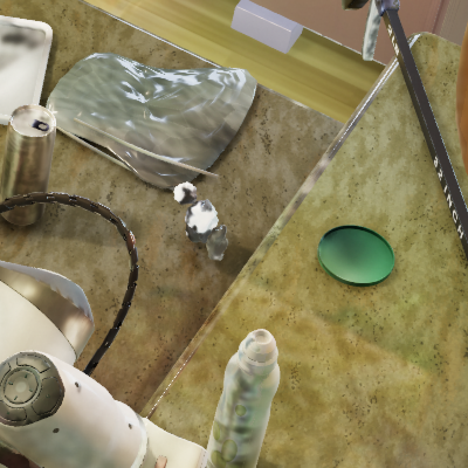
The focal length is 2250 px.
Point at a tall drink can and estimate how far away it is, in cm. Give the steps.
Pixel: (38, 138)
Opposite edges: (4, 151), (52, 157)
Span in the image = sqrt((52 - 4)**2 + (157 - 151)**2) = 48 px
Physical span ~ 5.5 cm
Distance from the camera = focal length * physical span / span in the image = 2250 * 5.5 / 48 = 257.8 cm
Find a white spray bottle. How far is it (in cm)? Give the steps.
Pixel: (240, 435)
Opposite edges: (218, 401), (270, 414)
Span in the image = sqrt((270 - 218)**2 + (414 - 401)**2) = 54 px
Physical span ~ 5.1 cm
Distance from the camera = focal length * physical span / span in the image = 2250 * 5.1 / 54 = 212.5 cm
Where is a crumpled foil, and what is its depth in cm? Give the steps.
Pixel: (198, 217)
Opposite edges: (177, 185), (222, 256)
Span in the image = sqrt((222 - 177)**2 + (256 - 185)**2) = 84 px
Physical span ~ 9.8 cm
Distance from the camera = focal length * physical span / span in the image = 2250 * 9.8 / 84 = 262.5 cm
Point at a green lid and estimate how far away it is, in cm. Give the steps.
Pixel: (355, 267)
Opposite edges: (317, 255), (394, 255)
Span in the image = 394 - 317 = 77 px
Physical span ~ 8.9 cm
Distance from the camera = focal length * physical span / span in the image = 2250 * 8.9 / 77 = 260.1 cm
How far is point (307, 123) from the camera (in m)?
2.847
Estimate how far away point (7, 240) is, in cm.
264.1
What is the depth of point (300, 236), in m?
2.492
